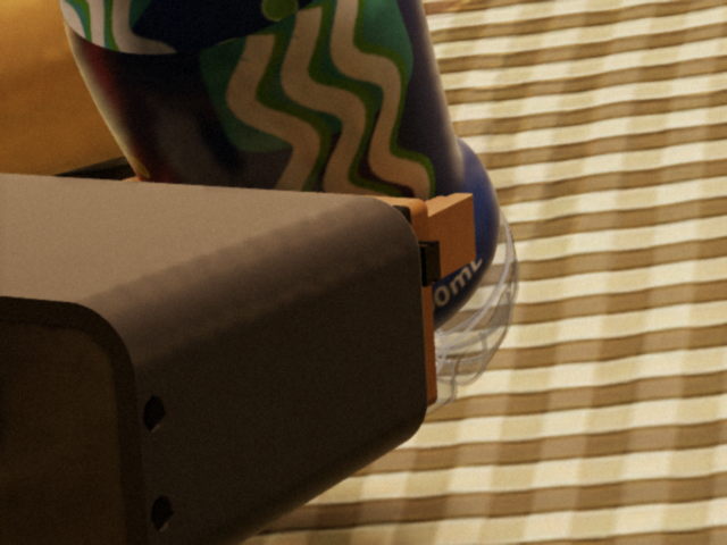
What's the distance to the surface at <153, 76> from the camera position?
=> I'd say 50.4 centimeters.
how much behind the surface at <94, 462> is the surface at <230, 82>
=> The surface at <230, 82> sits 10.8 centimeters further back.
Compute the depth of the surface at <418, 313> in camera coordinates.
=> Roughly 45.9 centimeters.
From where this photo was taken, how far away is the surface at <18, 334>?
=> Depth: 39.5 centimeters.
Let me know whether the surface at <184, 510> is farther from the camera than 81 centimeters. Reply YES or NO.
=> NO.
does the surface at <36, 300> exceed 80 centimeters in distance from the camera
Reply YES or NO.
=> NO.
